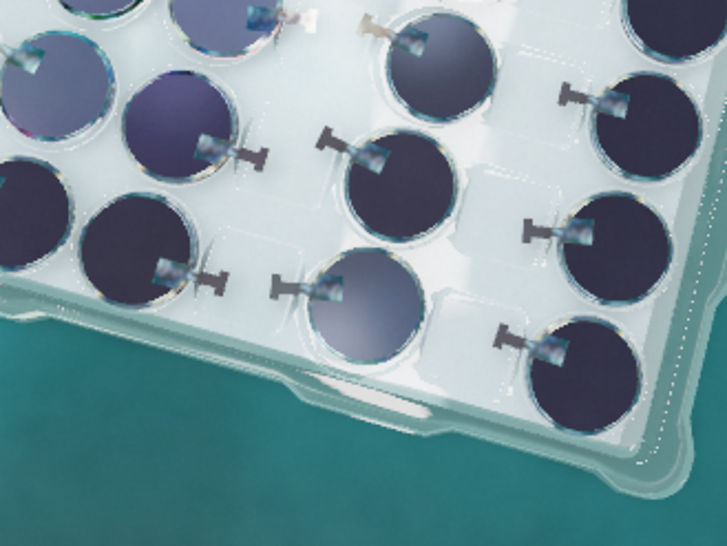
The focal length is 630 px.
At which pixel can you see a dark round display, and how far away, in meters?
(624, 259), 0.233 meters

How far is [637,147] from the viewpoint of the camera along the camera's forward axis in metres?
0.23

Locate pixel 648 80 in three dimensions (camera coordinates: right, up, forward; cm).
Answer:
(11.5, 7.8, 23.3)

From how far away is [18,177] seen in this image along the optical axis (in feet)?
0.87

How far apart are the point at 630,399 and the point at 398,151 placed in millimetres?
131

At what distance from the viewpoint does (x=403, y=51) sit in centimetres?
24.6

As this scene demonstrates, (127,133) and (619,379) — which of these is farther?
(127,133)

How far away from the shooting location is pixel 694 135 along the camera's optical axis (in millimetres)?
230

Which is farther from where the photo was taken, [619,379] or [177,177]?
[177,177]

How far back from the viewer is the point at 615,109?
0.23 m

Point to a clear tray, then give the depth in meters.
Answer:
(513, 281), 0.239 meters

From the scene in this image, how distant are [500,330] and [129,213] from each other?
0.15 m

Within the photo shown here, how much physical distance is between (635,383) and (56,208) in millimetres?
233

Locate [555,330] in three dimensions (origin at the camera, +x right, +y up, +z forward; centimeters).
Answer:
(7.5, -2.1, 23.6)

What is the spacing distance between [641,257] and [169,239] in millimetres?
184

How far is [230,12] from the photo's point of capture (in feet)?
0.84

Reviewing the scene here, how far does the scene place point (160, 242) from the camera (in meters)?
0.26

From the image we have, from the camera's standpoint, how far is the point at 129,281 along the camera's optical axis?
25.8cm
